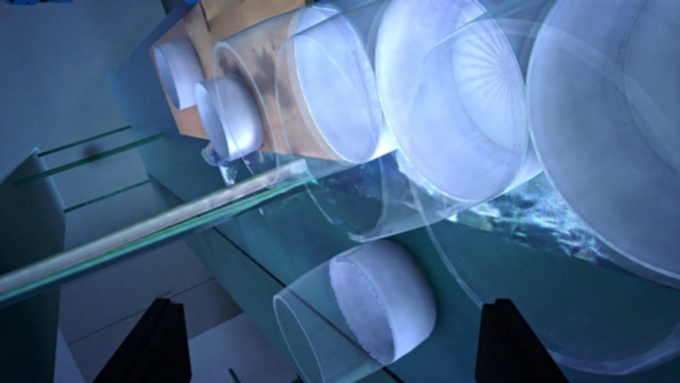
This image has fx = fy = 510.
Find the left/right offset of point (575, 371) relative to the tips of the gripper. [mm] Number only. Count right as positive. 227
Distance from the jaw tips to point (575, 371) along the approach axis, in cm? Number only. 29
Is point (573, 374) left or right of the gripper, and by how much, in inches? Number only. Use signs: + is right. 9
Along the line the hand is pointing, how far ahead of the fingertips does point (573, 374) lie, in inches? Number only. 11
